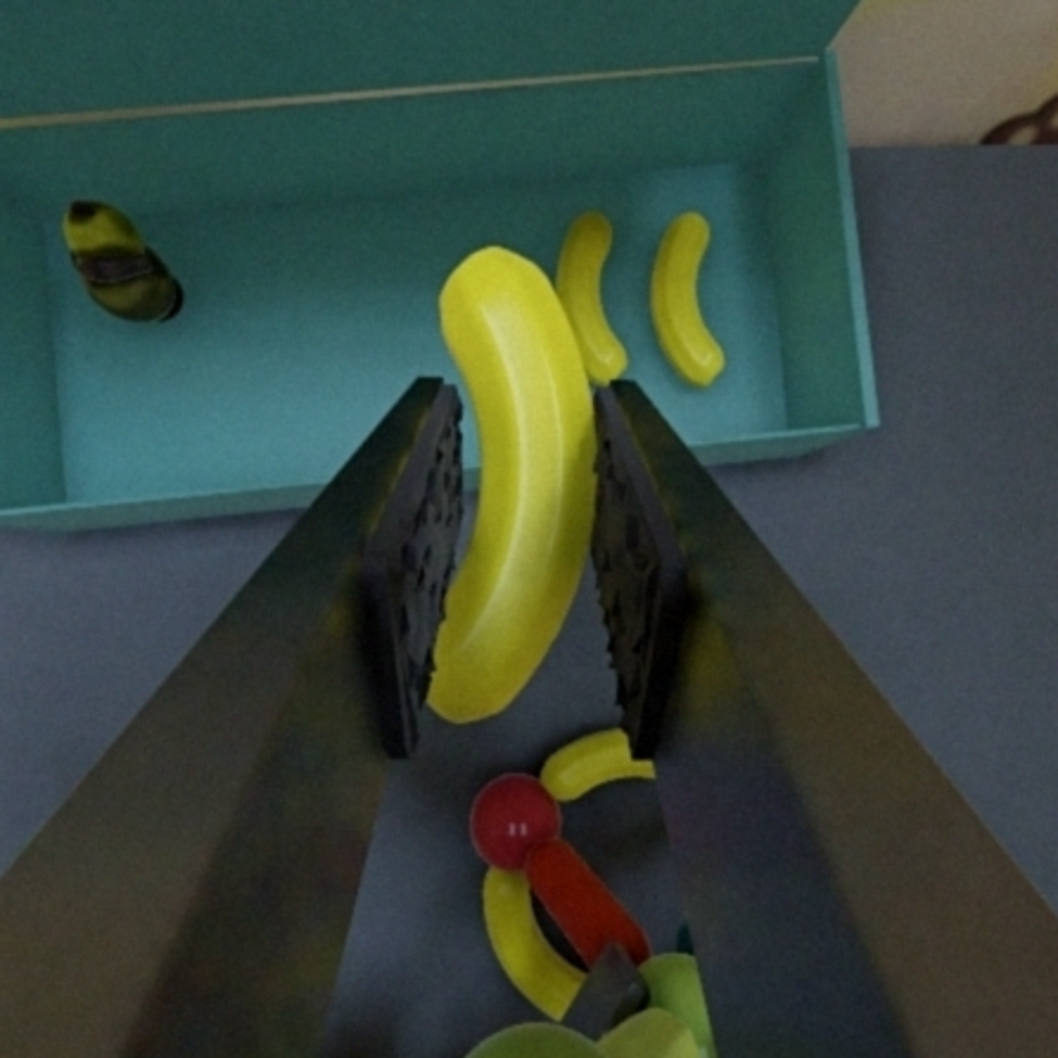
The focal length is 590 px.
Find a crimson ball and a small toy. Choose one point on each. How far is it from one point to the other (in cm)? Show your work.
Crimson ball: pixel (501, 829), depth: about 20.7 cm
Small toy: pixel (100, 264), depth: about 20.3 cm
Difference in the image plane: about 24.0 cm
Depth difference = 20.7 - 20.3 = 0.4 cm
Total distance = sqrt(difference in the image plane^2 + depth difference^2) = sqrt(24.0^2 + 0.4^2) = 24.0 cm
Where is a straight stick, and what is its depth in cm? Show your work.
Position in the image: (584, 902)
Edges: (560, 925), (608, 889)
Size in the image = sqrt((608 - 560)^2 + (925 - 889)^2) = 60 px
Actual size: about 1.8 cm
Distance from the camera = focal length * actual size / size in the image = 590 * 1.8 / 60 = 17.7 cm
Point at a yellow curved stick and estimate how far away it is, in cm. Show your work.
Position in the image: (530, 456)
Edges: (508, 704), (522, 258)
Size in the image = sqrt((522 - 508)^2 + (704 - 258)^2) = 446 px
Actual size: about 6.2 cm
Distance from the camera = focal length * actual size / size in the image = 590 * 6.2 / 446 = 8.2 cm
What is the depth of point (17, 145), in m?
0.204
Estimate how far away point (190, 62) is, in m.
0.175
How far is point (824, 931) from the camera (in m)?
0.024
